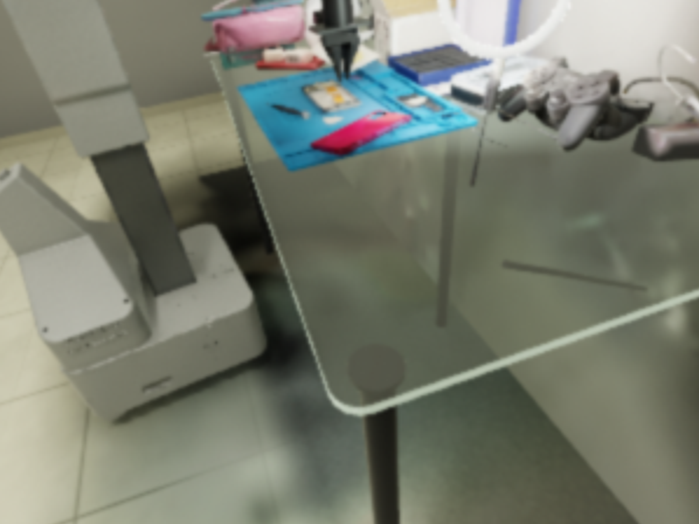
**Estimate the distance between the camera and the crimson phone back cover near (386, 120). Answer in m. No need to be exact. Return JSON.**
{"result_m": 0.73}

**what depth is the disassembled phone near (333, 101) at
Answer in m. No need to be exact. Return JSON.**
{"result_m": 0.85}

**If I'm looking through this camera, how far away is the blue repair mat near (293, 143)? Answer in m. No need to be exact. Return JSON.**
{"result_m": 0.71}

**Can you tell how far the pink bag near (239, 40) is from the camera? Answer in m. No need to be exact. Return JSON.**
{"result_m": 1.10}

